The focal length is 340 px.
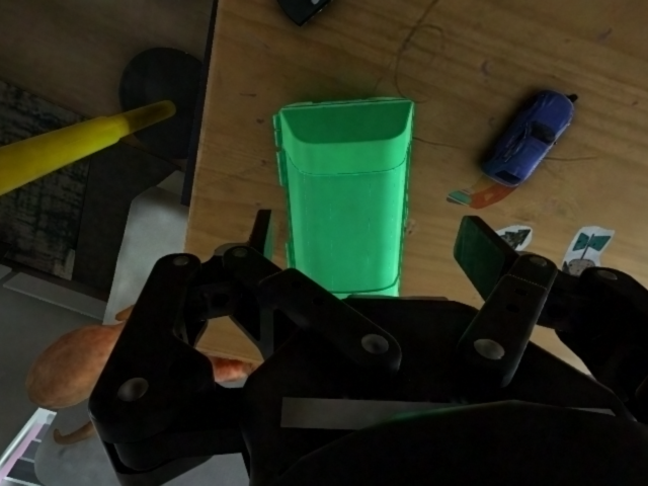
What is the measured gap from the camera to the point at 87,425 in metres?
0.789

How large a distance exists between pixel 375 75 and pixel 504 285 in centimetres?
20.2

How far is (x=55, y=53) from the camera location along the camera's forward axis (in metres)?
1.026

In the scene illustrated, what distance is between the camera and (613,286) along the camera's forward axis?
0.110 metres

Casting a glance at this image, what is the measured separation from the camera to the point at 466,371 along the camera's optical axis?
3.01 inches

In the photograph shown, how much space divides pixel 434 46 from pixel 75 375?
896mm

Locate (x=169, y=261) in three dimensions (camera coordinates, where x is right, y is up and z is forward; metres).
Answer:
(-0.049, -0.006, 0.106)

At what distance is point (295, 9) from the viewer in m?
0.219

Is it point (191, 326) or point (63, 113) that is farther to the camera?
point (63, 113)

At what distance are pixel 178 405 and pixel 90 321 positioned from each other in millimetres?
1655

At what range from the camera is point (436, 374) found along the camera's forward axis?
0.255 ft

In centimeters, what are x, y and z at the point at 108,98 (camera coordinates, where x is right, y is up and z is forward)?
(-71.5, 47.8, 109.4)

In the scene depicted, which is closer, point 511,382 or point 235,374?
point 511,382

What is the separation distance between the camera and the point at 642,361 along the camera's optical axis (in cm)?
10.2

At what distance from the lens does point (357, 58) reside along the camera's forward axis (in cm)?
24.6

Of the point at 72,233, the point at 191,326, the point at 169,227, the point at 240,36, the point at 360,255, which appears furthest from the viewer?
the point at 72,233

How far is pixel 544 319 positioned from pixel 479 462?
102 mm
